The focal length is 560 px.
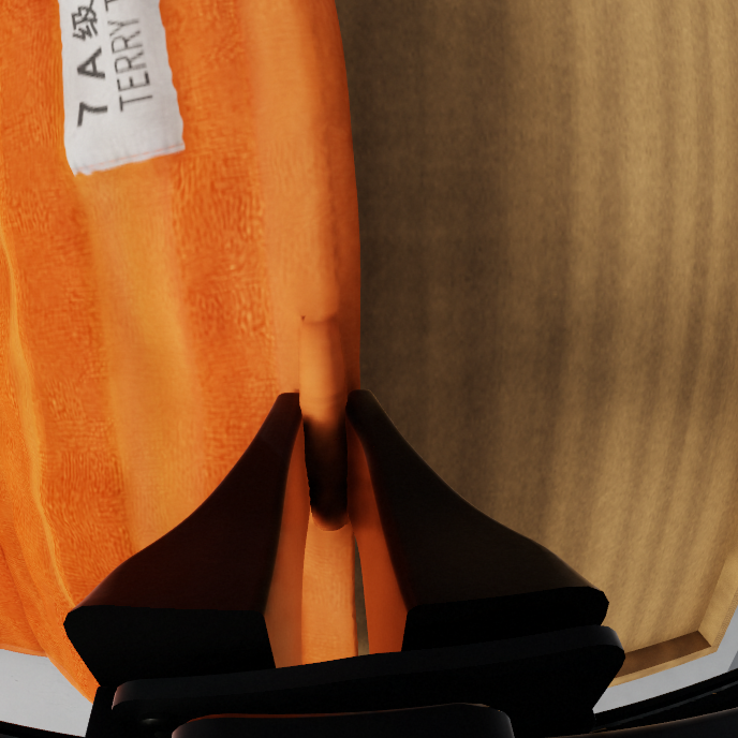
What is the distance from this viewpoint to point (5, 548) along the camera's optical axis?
0.204 meters

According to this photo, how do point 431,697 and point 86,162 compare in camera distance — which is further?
point 86,162

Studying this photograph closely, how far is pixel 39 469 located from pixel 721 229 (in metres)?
0.283

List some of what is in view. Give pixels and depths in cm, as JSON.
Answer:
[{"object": "wooden tray wall", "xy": [723, 601], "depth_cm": 27.7}]

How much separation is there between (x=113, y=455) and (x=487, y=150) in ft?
0.532

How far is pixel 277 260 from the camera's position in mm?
114

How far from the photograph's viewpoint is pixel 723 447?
252mm

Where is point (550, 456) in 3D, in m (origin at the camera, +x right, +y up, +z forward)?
(0.079, -0.038, 0.236)

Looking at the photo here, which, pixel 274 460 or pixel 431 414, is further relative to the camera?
pixel 431 414

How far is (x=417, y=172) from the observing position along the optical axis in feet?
0.631

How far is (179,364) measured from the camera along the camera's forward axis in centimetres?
12.9

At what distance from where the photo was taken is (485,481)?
0.234m

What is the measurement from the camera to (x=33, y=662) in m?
0.248

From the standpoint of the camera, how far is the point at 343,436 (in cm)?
10.9

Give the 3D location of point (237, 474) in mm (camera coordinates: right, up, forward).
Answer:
(-20, -17, 86)

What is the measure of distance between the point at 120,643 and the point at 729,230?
269mm

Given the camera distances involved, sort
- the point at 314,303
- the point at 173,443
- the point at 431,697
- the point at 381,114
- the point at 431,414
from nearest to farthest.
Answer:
the point at 431,697
the point at 314,303
the point at 173,443
the point at 381,114
the point at 431,414

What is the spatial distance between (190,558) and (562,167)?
0.637ft
